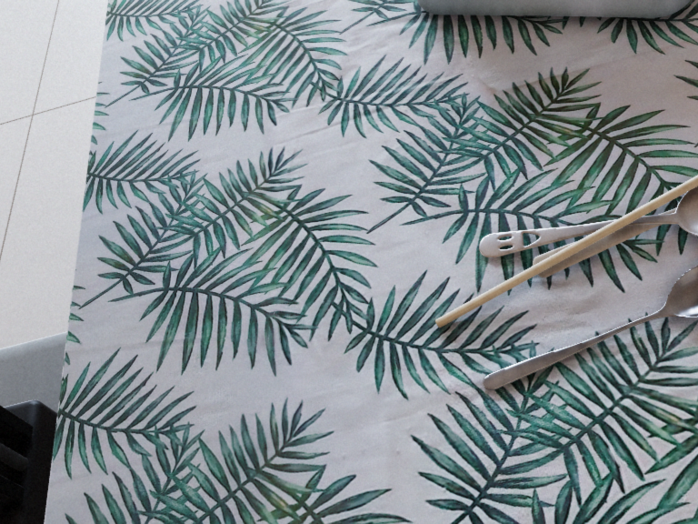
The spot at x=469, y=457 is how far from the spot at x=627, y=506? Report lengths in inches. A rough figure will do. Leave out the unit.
3

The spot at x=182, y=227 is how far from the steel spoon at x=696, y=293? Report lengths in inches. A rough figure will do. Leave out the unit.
14

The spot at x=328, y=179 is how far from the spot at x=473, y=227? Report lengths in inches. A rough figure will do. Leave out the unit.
5

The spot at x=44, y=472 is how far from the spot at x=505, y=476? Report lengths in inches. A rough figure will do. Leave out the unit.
24

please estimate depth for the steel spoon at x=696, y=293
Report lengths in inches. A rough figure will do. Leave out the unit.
17

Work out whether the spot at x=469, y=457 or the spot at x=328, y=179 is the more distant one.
spot at x=328, y=179

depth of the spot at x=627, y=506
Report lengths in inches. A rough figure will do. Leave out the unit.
15

